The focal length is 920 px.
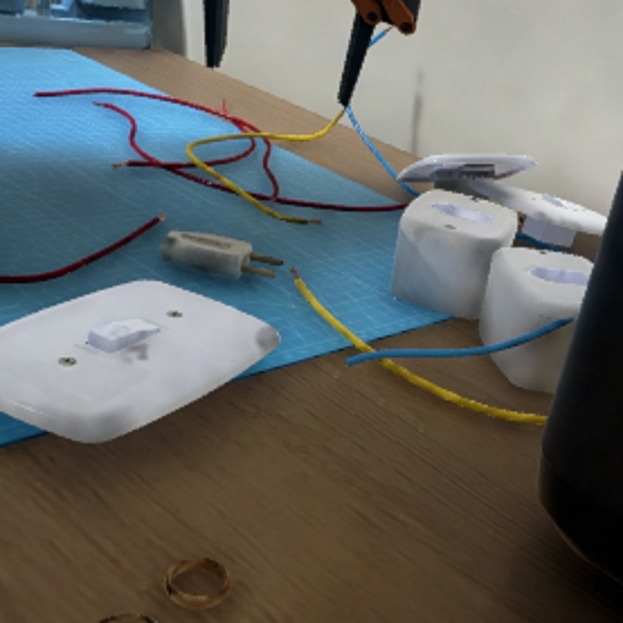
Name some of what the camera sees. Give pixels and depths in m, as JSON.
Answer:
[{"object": "white socket box", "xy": [453, 259], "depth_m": 0.501}, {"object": "white plug", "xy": [196, 253], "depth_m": 0.510}]

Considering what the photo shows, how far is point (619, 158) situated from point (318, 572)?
1.666 feet

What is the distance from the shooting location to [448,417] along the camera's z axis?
0.413 metres

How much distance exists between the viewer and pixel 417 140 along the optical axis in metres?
0.852

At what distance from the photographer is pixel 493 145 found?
79.1cm

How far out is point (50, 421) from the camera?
0.322 m

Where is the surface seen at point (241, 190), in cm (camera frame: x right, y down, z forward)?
(-4.4, -7.8, 64.3)

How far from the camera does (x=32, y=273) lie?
0.486 meters

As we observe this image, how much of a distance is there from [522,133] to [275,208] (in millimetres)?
246

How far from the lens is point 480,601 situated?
0.297 m

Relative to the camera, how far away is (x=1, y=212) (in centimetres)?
55.6

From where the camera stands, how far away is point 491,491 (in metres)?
0.361

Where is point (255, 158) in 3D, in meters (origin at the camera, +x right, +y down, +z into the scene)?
(-0.040, -0.114, 0.742)
